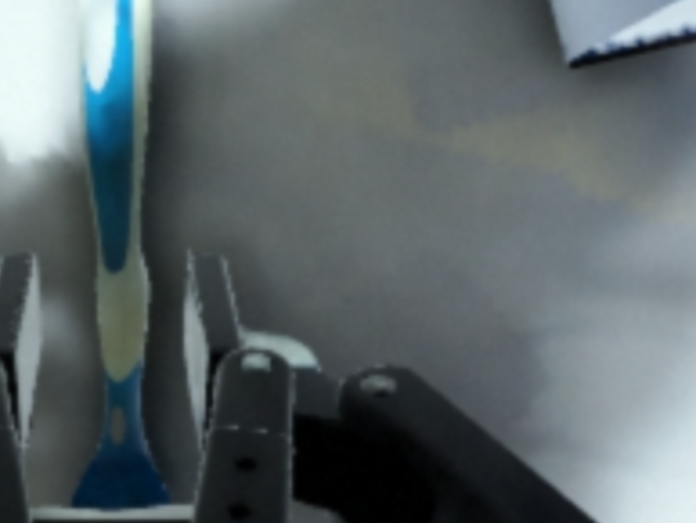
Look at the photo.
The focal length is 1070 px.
| the baby spoon at [106, 113] camera distance | 0.212 m. |
| sensor-to-spot at pixel [477, 229] distance | 0.229 m. |
| the spot at pixel [142, 268] depth | 0.221 m. |
| the spot at pixel [470, 268] observed depth | 0.229 m. |
| the spot at pixel [517, 477] vs the spot at pixel [438, 73] farther | The spot at pixel [438, 73]. |
| depth at the spot at pixel [636, 319] | 0.230 m. |
